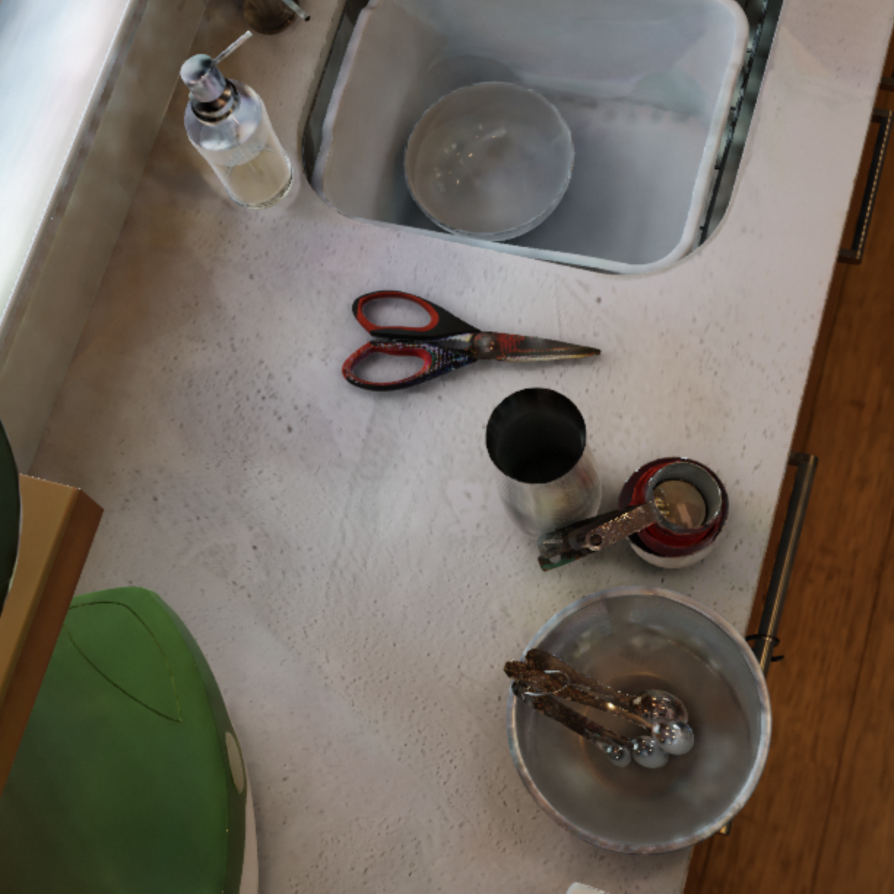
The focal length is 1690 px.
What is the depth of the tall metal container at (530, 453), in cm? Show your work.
Physical size ≈ 7.7 cm
Opposite edges: (495, 475), (589, 445)
Apparent size = sqrt((589 - 495)^2 + (475 - 445)^2) = 99 px
Depth = focal length * physical size / apparent size = 1690 * 7.7 / 99 = 131.4 cm
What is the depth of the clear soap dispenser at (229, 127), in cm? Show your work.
Physical size ≈ 6.8 cm
Opposite edges: (190, 140), (268, 116)
Apparent size = sqrt((268 - 190)^2 + (140 - 116)^2) = 82 px
Depth = focal length * physical size / apparent size = 1690 * 6.8 / 82 = 140.1 cm
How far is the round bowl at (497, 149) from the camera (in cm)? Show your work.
Physical size ≈ 16.9 cm
Opposite edges: (403, 161), (573, 161)
Apparent size = 573 - 403 = 170 px
Depth = focal length * physical size / apparent size = 1690 * 16.9 / 170 = 168.0 cm
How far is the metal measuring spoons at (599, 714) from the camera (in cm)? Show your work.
Physical size ≈ 15.1 cm
Opposite edges: (512, 685), (692, 745)
Apparent size = sqrt((692 - 512)^2 + (745 - 685)^2) = 190 px
Depth = focal length * physical size / apparent size = 1690 * 15.1 / 190 = 134.3 cm
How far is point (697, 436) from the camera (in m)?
1.396
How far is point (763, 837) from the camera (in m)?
2.169
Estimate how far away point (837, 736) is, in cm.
220.0
